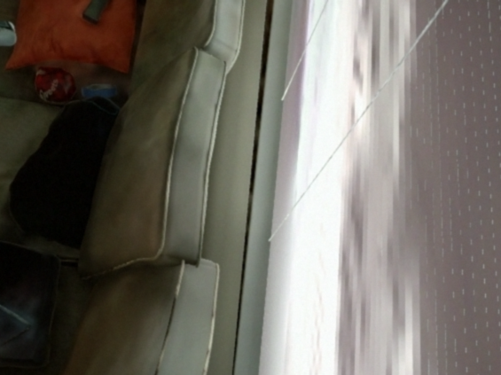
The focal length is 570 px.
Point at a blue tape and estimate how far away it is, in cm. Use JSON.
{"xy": [108, 92], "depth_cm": 175.8}
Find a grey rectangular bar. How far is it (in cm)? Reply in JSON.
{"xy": [93, 6], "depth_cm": 174.0}
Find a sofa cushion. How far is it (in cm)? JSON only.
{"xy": [171, 198], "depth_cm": 125.7}
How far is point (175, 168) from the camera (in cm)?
128.9
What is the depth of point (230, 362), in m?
1.37
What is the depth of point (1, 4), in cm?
187.9
